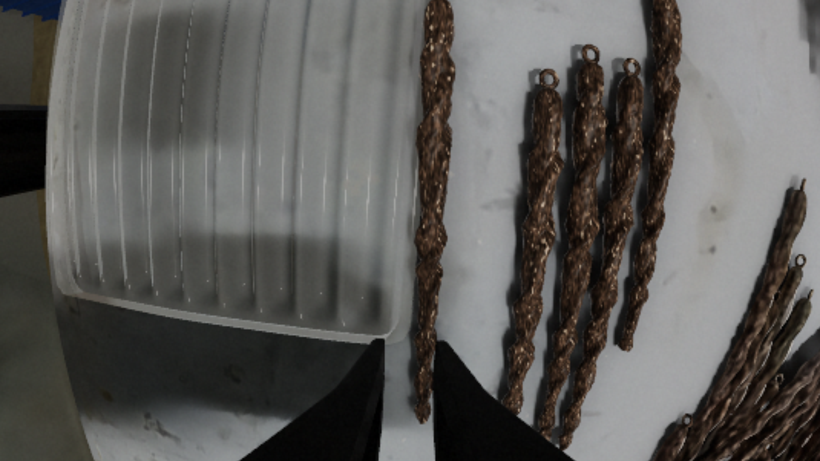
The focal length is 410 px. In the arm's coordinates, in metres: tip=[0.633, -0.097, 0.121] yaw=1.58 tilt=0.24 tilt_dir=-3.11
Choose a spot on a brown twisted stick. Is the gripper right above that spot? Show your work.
Brown twisted stick: at (549, 100)
Spot straight below the gripper: (409, 317)
Error right in the picture ≈ 0.041 m
Error up in the picture ≈ 0.077 m
Picture right, in the arm's axes = (cos(yaw), sin(yaw)) = (cos(1.58), sin(1.58)) = (-0.009, 1.000)
Picture up, in the arm's axes = (-sin(yaw), cos(yaw)) = (-1.000, -0.009)
Move = error right × picture right + error up × picture up = 0.041 × (-0.009, 1.000) + 0.077 × (-1.000, -0.009) = (-0.077, 0.040) m
Target = tip + move = (0.633, -0.097) + (-0.077, 0.040) = (0.556, -0.057) m
Distance to move = √((-0.077)² + 0.040²) = 0.087 m
Lined up (within 0.02 m)? 0.087 ≥ 0.02, so no
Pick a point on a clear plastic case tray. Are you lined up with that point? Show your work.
Clear plastic case tray: at (285, 83)
Spot straight below the gripper: (409, 317)
Error right in the picture ≈ -0.041 m
Error up in the picture ≈ 0.079 m
Picture right, in the arm's axes = (cos(yaw), sin(yaw)) = (cos(1.58), sin(1.58)) = (-0.009, 1.000)
Picture up, in the arm's axes = (-sin(yaw), cos(yaw)) = (-1.000, -0.009)
Move = error right × picture right + error up × picture up = -0.041 × (-0.009, 1.000) + 0.079 × (-1.000, -0.009) = (-0.079, -0.042) m
Target = tip + move = (0.633, -0.097) + (-0.079, -0.042) = (0.554, -0.139) m
Distance to move = √((-0.079)² + (-0.042)²) = 0.089 m
Lined up (within 0.02 m)? 0.089 ≥ 0.02, so no
